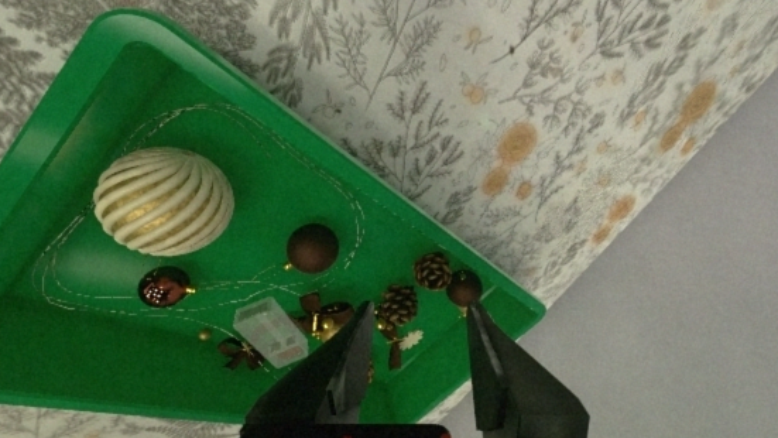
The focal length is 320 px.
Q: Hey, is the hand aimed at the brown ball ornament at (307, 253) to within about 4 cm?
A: no
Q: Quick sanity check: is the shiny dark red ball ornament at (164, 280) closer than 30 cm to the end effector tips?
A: yes
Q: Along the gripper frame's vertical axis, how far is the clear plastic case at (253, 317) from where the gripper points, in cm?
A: 4.4 cm down
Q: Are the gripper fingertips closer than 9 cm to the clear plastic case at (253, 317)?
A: no
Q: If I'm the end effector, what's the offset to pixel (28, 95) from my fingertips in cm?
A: 20.7 cm left, 12.2 cm up and 1.5 cm forward
